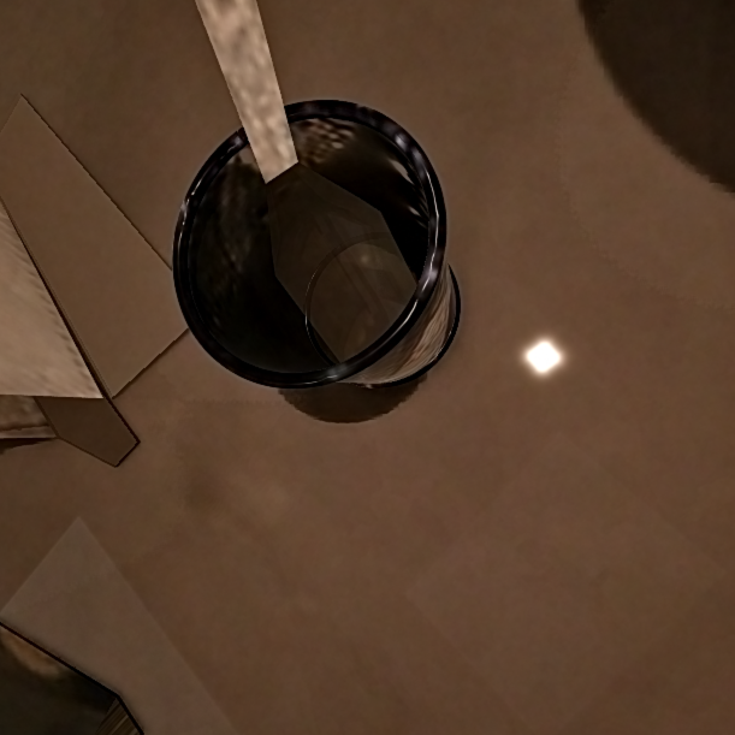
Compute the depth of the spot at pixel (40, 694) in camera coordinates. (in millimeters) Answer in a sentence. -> The depth is 270 millimeters.
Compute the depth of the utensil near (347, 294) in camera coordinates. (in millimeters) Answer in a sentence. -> The depth is 209 millimeters.
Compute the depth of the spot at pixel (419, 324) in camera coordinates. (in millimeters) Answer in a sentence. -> The depth is 151 millimeters.
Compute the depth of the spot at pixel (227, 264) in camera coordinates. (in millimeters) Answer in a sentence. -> The depth is 183 millimeters.
